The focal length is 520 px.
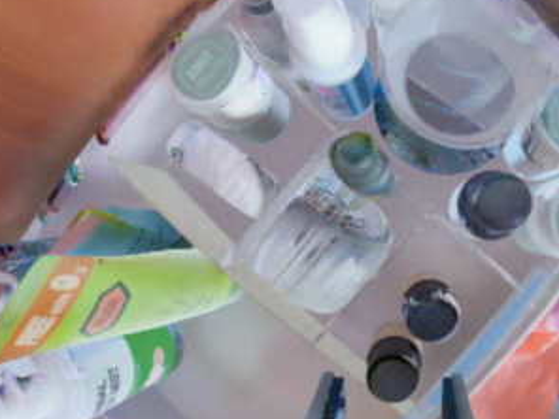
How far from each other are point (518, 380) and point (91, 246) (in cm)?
27.4

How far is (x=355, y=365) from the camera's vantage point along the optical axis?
9.06 inches

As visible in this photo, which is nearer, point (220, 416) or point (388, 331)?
point (388, 331)

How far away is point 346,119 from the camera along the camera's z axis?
0.245m

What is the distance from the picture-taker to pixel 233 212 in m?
0.262

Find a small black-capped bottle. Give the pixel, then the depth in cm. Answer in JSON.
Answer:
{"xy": [389, 363], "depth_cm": 18.4}

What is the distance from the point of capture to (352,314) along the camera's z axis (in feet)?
0.806

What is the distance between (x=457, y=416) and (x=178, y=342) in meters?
0.155

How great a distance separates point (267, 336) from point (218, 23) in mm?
149

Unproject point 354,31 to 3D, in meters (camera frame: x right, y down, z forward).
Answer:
(0.025, -0.063, 0.173)

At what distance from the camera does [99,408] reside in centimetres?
18.7

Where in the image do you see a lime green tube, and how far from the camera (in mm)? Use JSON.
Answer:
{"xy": [46, 293], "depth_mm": 124}

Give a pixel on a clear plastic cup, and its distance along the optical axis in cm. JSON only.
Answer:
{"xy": [435, 57], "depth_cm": 15.9}

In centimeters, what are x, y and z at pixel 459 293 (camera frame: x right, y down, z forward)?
(8.4, 4.2, 23.4)

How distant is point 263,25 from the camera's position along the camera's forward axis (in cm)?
17.7

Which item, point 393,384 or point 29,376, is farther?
point 393,384

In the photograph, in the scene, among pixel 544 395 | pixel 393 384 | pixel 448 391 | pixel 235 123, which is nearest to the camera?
pixel 448 391

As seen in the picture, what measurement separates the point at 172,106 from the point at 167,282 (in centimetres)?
8.9

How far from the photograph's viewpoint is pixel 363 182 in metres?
0.195

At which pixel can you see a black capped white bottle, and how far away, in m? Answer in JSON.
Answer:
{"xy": [484, 204], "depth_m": 0.162}

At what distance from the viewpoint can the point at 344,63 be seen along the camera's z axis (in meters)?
0.174
